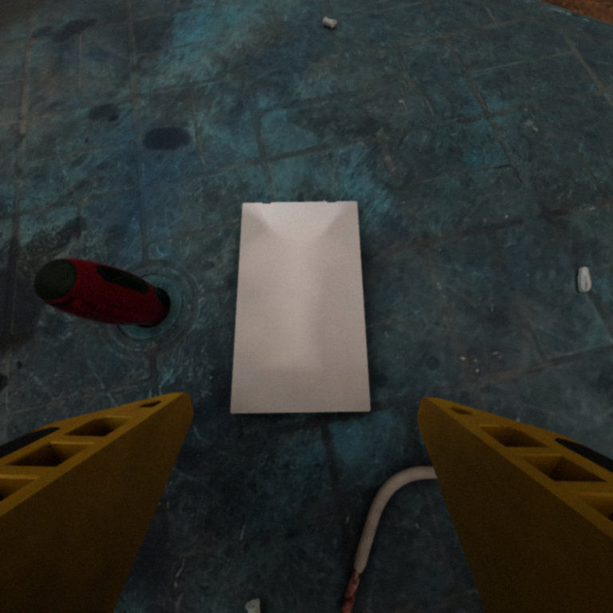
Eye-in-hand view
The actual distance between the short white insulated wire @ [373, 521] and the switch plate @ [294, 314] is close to eleven centimetres.
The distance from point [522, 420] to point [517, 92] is twenty-four centimetres.
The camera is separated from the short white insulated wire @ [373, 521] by eleven centimetres.
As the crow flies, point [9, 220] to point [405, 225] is twenty-eight centimetres.
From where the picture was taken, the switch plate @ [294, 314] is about twelve centimetres away.
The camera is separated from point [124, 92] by eighteen centimetres.
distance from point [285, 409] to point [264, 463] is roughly four centimetres
